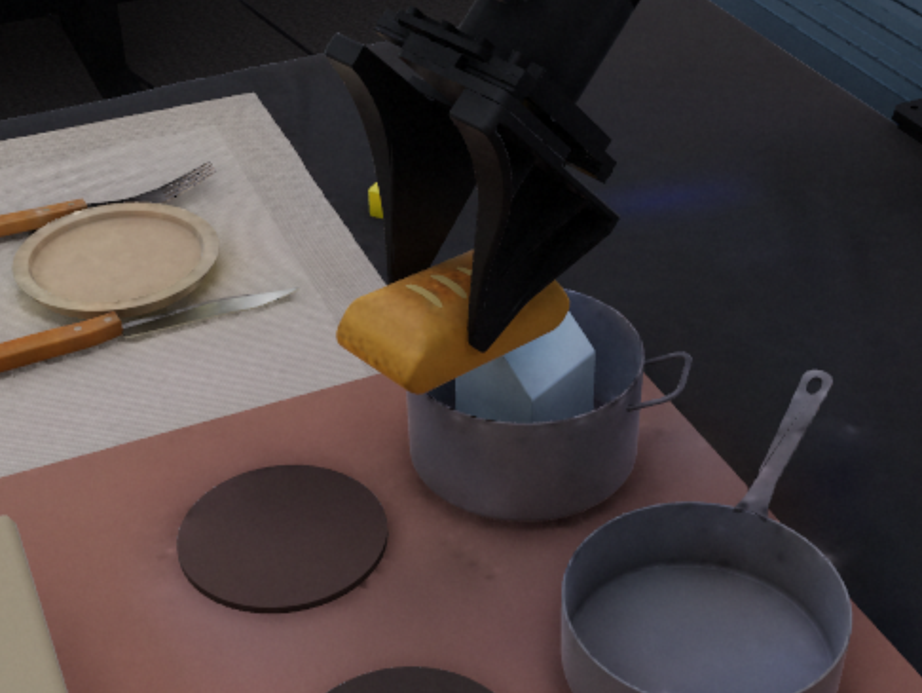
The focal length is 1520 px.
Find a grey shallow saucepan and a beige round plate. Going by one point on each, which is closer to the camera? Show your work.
Grey shallow saucepan: at (661, 673), depth ≈ 63.0 cm
Beige round plate: at (129, 257), depth ≈ 97.9 cm
Depths: 63.0 < 97.9
Closer: grey shallow saucepan
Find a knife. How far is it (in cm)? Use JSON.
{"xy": [52, 337], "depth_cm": 89.6}
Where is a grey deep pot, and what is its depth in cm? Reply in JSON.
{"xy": [460, 469], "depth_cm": 70.1}
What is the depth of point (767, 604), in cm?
66.1
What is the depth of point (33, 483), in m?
0.75
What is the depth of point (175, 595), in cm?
68.1
